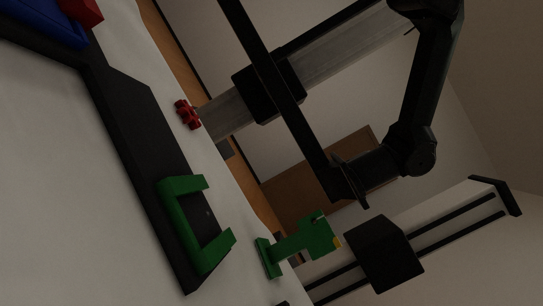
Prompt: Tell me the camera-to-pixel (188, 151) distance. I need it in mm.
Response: 251 millimetres

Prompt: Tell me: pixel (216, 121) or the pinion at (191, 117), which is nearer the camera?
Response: the pinion at (191, 117)

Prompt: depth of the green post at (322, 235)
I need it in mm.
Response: 278 millimetres

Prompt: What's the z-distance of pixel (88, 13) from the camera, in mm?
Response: 151 millimetres

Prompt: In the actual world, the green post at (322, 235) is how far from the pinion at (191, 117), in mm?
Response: 203 millimetres

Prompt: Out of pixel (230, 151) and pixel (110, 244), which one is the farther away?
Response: pixel (230, 151)

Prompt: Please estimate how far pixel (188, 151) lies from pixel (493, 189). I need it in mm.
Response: 998 millimetres

